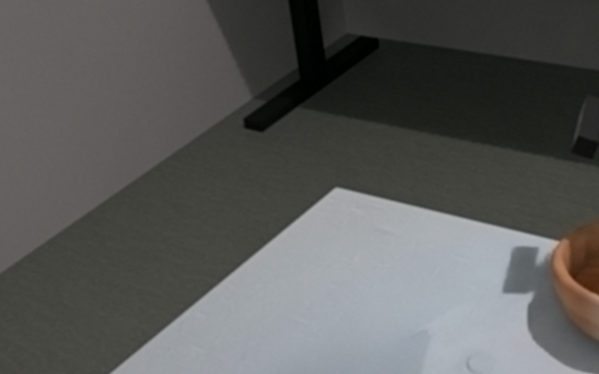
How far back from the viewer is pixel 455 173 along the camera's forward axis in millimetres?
3273

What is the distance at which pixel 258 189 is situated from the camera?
334.9 cm

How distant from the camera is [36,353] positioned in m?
2.808

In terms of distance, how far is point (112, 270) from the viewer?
3084 mm

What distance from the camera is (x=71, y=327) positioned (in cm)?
288.6

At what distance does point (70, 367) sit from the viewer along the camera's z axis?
2.744 m

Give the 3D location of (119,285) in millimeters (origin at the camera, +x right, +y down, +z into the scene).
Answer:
(-457, 251, 3016)

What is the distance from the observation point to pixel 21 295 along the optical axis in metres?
3.041

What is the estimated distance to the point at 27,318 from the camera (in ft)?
9.655

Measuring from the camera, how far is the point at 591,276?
141.3 cm
